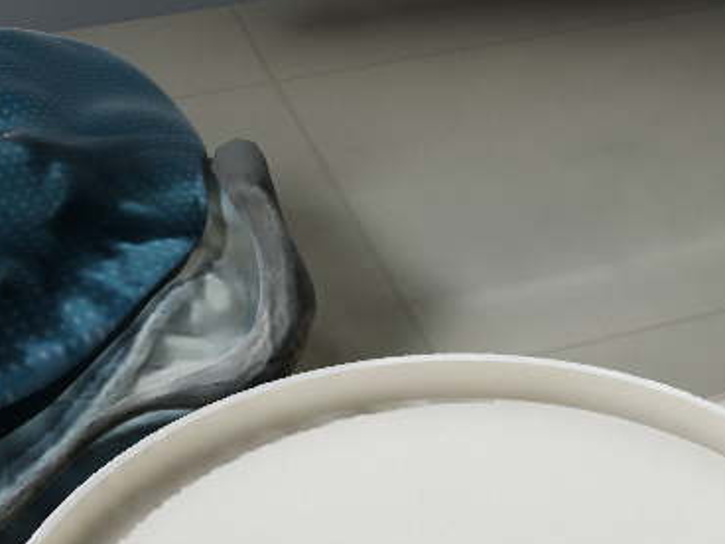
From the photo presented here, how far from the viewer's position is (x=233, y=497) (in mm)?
106

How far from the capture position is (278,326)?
90.0cm

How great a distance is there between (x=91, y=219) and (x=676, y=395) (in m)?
0.940

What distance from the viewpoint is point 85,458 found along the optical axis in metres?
0.926

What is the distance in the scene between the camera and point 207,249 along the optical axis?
1.079 metres

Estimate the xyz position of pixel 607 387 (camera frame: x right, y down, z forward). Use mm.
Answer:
(20, 9, 111)

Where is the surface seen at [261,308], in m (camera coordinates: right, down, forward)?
(-0.067, 0.024, 0.925)

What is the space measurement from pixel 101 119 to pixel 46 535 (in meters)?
1.096

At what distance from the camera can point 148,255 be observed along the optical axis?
1011 millimetres

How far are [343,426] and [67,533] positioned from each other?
0.024 meters

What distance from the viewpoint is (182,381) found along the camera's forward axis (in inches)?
34.25

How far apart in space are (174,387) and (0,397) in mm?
118

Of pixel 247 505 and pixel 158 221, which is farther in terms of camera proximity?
pixel 158 221

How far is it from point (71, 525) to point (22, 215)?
36.79 inches

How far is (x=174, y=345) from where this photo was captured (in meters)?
0.989

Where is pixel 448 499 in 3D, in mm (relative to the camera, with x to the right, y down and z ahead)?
(6, 17, 105)

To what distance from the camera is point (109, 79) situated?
1285mm

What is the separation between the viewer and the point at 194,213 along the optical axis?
1.058 m
